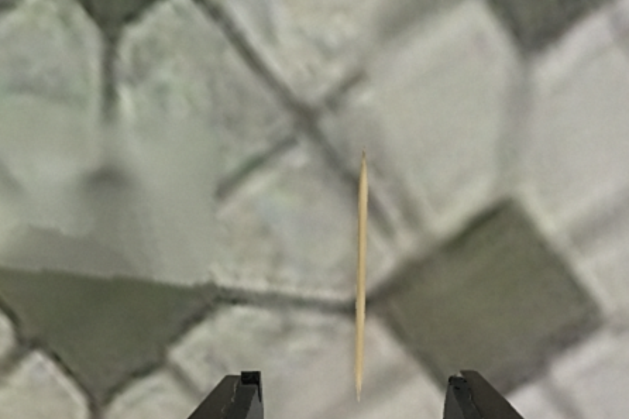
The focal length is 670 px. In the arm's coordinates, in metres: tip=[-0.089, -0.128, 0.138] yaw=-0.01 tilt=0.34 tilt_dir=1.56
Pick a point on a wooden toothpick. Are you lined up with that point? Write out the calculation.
Wooden toothpick: pixel (361, 219)
Going straight down, the gripper lands at: (350, 289)
Gap right in the image ≈ 0.003 m
Gap up in the image ≈ 0.018 m
Image right, in the arm's axes = (cos(yaw), sin(yaw)) = (cos(-0.01), sin(-0.01)) = (1.000, -0.010)
Image up, in the arm's axes = (-sin(yaw), cos(yaw)) = (0.010, 1.000)
Move = gap right × image right + gap up × image up = 0.003 × (1.000, -0.010) + 0.018 × (0.010, 1.000) = (0.003, 0.018) m
Goal = tip + move = (-0.089, -0.128) + (0.003, 0.018) = (-0.086, -0.110) m
Distance to move = √(0.003² + 0.018²) = 0.018 m
Lined up (within 0.02 m)? 0.018 < 0.02, so yes
